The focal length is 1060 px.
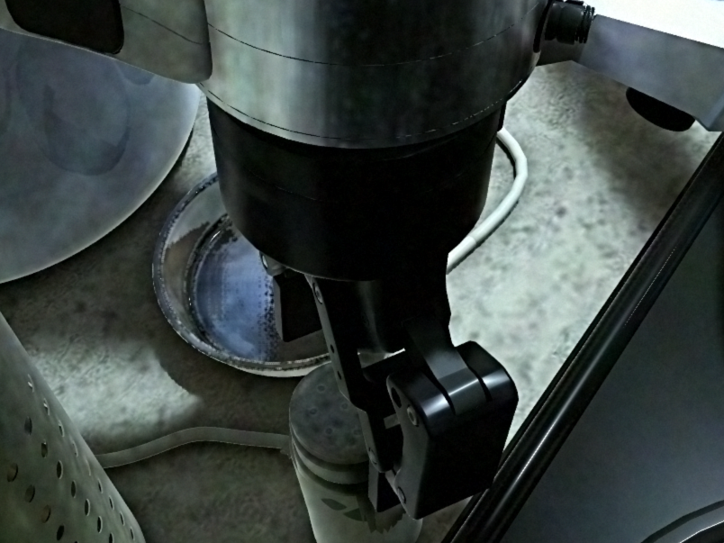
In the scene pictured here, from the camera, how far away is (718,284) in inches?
18.66

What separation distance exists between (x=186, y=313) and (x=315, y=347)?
0.223 ft

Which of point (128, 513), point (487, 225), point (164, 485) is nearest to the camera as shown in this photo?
point (128, 513)

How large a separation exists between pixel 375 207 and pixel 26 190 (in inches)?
11.42

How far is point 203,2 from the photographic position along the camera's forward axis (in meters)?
0.208

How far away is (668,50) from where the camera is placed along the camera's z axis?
246 mm

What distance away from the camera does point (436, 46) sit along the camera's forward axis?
20.5 centimetres

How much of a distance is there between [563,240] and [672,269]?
0.234ft

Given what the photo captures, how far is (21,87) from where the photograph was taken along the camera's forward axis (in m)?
0.446

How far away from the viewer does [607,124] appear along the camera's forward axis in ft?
1.902

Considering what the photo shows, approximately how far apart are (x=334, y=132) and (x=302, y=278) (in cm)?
16.3

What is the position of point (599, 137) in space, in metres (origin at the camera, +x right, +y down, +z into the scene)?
(0.128, -0.073, 0.575)

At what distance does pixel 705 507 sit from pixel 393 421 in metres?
0.136

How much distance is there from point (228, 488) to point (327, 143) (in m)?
0.285

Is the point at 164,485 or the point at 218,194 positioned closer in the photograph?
the point at 164,485

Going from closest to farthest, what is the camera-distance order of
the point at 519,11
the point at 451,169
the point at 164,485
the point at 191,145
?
the point at 519,11, the point at 451,169, the point at 164,485, the point at 191,145

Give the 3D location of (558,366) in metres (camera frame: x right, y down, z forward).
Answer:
(0.091, 0.044, 0.495)

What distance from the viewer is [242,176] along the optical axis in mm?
255

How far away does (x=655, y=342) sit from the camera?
1.508 feet

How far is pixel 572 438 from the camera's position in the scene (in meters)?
0.437

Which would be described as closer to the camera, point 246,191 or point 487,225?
point 246,191

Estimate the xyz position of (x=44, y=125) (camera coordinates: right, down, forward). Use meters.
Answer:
(-0.142, -0.065, 0.468)

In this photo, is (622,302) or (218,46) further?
(622,302)
